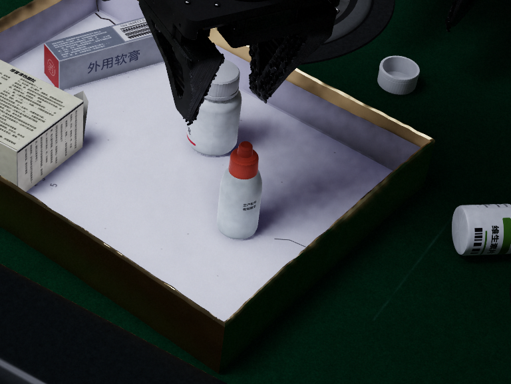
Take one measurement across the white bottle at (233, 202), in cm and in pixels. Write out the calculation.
Physical size ≈ 2.7 cm
Opposite edges: (218, 201), (260, 206)
Size in the image = √((260 − 218)² + (206 − 201)²) = 42 px
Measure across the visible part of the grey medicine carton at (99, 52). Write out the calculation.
Physical size ≈ 3.6 cm
Opposite edges: (94, 30), (106, 77)
Size in the image = √((106 − 94)² + (77 − 30)²) = 49 px
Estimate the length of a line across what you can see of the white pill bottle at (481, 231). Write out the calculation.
Physical size ≈ 3.3 cm
Opposite edges: (481, 204), (481, 255)
Size in the image = 255 − 204 = 51 px
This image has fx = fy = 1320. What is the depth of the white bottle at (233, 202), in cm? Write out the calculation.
Depth = focal length × physical size / size in the image = 1320 × 2.7 / 42 = 84.9 cm
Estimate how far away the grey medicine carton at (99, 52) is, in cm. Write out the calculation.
Depth = focal length × physical size / size in the image = 1320 × 3.6 / 49 = 97.0 cm
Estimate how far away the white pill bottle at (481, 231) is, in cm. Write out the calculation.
Depth = focal length × physical size / size in the image = 1320 × 3.3 / 51 = 85.4 cm
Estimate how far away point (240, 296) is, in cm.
82.6
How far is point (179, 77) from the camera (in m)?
0.79
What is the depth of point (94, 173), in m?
0.90
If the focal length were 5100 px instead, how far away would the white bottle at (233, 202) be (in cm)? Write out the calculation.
Depth = focal length × physical size / size in the image = 5100 × 2.7 / 42 = 327.9 cm
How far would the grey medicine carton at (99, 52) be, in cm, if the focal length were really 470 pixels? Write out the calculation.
Depth = focal length × physical size / size in the image = 470 × 3.6 / 49 = 34.5 cm
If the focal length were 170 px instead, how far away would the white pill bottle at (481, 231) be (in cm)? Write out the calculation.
Depth = focal length × physical size / size in the image = 170 × 3.3 / 51 = 11.0 cm
